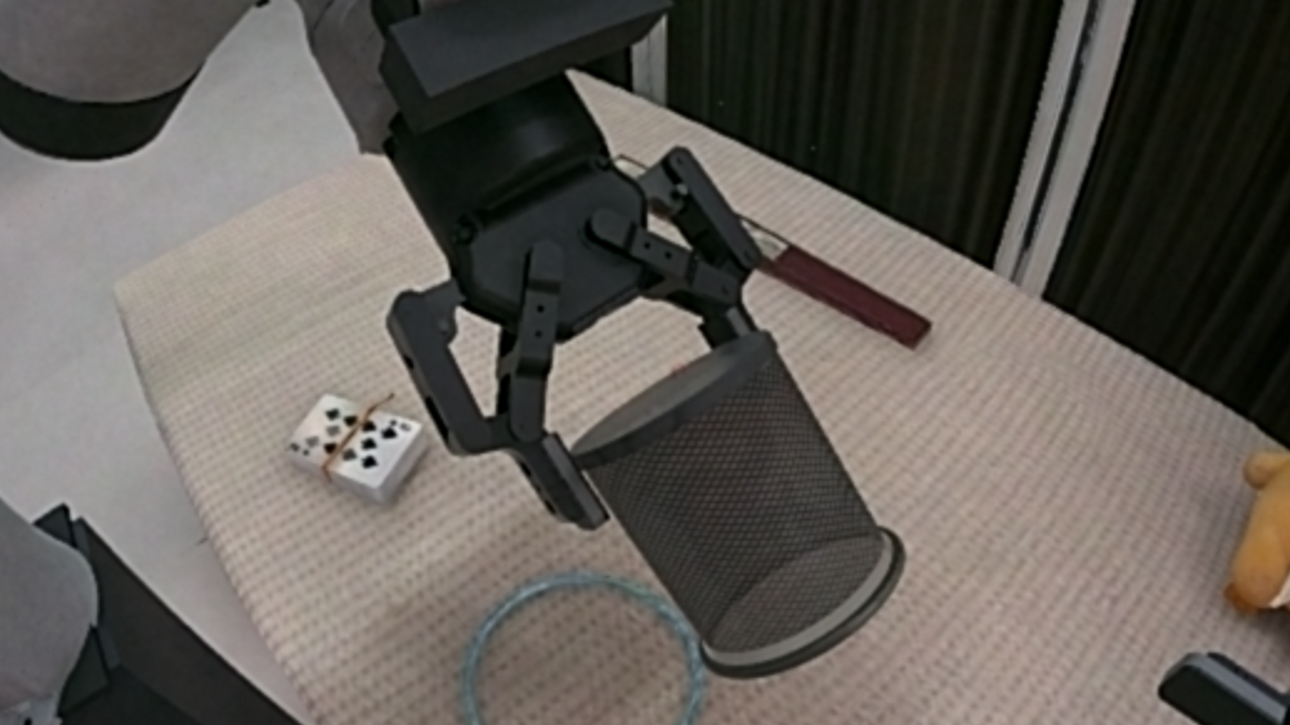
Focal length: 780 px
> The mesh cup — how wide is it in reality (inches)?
3.0
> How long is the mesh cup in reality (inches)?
4.5
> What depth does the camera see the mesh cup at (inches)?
9.5
